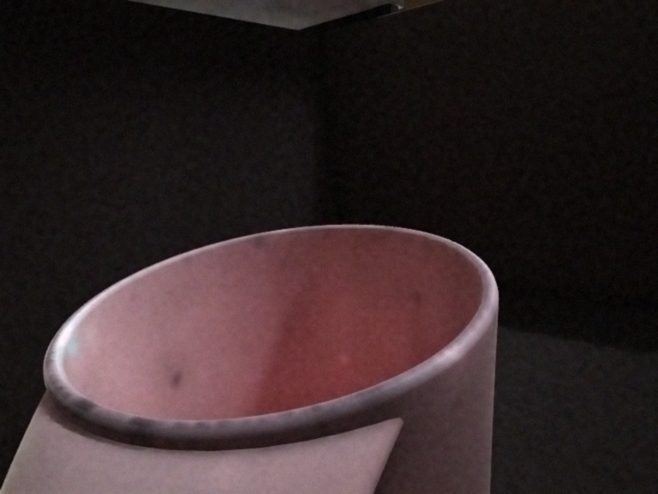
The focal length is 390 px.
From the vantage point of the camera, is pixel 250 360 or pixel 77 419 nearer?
pixel 77 419

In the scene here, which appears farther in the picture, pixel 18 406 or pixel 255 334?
pixel 18 406

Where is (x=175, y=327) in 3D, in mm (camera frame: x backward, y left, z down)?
(-103, 40, 21)

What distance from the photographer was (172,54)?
20.3 cm

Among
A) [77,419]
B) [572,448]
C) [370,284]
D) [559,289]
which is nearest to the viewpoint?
[77,419]

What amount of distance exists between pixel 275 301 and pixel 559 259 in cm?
21.9

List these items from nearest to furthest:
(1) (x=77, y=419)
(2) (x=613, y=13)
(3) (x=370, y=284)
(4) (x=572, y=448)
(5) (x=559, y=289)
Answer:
1. (1) (x=77, y=419)
2. (3) (x=370, y=284)
3. (4) (x=572, y=448)
4. (2) (x=613, y=13)
5. (5) (x=559, y=289)

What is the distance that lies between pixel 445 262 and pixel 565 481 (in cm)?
11.0

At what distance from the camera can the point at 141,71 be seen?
19.0 centimetres

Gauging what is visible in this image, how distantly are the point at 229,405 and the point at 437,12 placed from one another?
0.849 ft

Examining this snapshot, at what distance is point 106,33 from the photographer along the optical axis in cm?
17.6

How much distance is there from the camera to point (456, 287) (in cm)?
8.6

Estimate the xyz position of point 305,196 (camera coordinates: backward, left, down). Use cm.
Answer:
(-30.5, 1.8, -3.9)

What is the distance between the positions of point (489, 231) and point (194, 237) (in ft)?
0.65

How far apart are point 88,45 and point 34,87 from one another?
31 millimetres

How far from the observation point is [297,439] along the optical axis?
0.04 meters

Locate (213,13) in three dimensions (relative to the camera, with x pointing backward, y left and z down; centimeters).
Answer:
(-25.3, 7.4, -15.0)

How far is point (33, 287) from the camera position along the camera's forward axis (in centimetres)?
16.0

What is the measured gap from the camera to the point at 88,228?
176 mm

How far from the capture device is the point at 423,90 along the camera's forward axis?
273 millimetres

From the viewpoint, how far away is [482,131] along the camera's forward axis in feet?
0.85

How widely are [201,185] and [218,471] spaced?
202 millimetres
